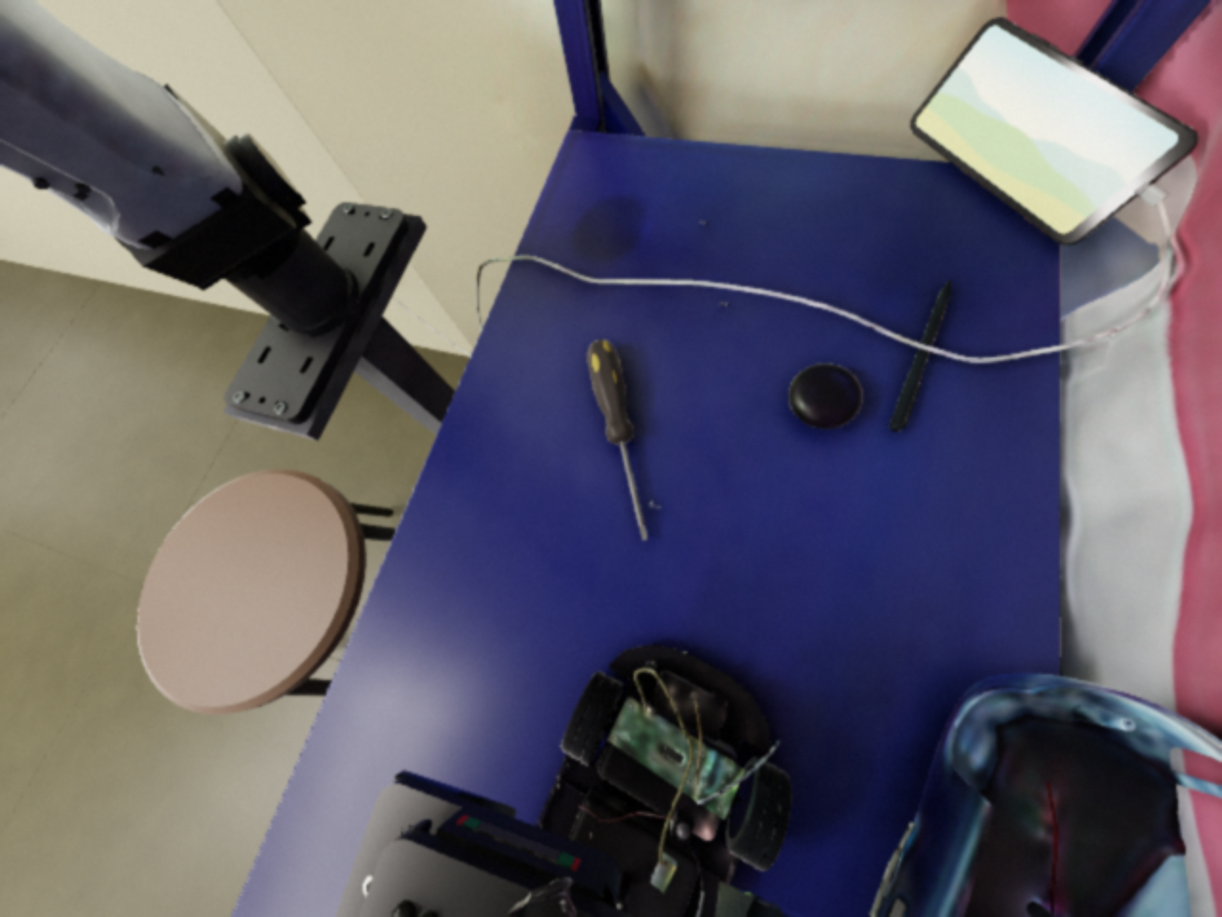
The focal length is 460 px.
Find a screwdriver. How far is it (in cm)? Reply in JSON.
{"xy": [611, 392], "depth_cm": 31.6}
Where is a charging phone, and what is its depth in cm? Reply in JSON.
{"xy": [1070, 127], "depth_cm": 30.9}
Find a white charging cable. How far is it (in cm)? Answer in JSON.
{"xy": [1159, 195], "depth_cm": 28.7}
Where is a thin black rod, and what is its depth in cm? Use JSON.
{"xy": [900, 419], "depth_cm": 29.7}
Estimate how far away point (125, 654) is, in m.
1.105
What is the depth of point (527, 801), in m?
0.261
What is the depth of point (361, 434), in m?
1.222
